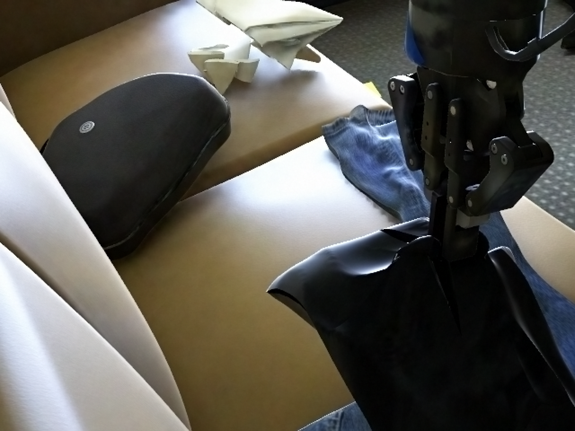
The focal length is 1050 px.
- What's the distance from my viewpoint to point (327,120)?
- 4.7 feet
- distance point (313,163) and point (443,128)
- 2.3 feet
- Is the distance from the camera to point (313,163) smaller than the distance from the camera to point (443,128)?
- no
- Along the viewing direction, how far away is point (78,180)?
- 4.2 feet
- Is point (560,233) further away from the camera than point (36,4)?
- no
- Estimate the camera's range to point (97,351).
- 1.8 feet
